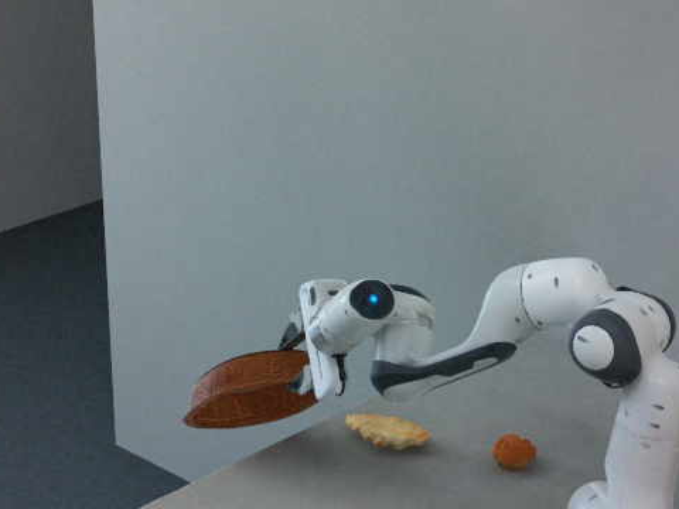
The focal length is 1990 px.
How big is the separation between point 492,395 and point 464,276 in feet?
1.44

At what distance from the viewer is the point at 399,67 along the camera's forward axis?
13.859ft

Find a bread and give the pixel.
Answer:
(393, 434)

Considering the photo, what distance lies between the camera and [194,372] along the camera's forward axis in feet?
16.52

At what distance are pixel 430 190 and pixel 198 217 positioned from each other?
2.622ft

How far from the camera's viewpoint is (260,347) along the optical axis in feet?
15.80

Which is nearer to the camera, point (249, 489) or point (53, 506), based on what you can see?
point (249, 489)

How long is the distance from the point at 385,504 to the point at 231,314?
1447 mm

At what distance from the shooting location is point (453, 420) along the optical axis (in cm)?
378.6

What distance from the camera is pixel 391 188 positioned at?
4345mm

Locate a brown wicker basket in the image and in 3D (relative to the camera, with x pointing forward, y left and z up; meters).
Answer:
[214, 403], at (3.744, 0.235, -0.281)

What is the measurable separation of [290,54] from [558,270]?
5.070ft

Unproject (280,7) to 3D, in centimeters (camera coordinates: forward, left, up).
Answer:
(443.5, 13.1, 55.0)

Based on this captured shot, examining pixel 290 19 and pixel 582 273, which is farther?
pixel 290 19

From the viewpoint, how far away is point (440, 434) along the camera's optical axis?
3732 millimetres

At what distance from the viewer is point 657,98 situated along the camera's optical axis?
3.77 metres

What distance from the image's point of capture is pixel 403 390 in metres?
3.19

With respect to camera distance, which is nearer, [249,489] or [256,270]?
[249,489]

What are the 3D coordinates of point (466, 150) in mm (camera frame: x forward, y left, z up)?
(4154, -264, 217)
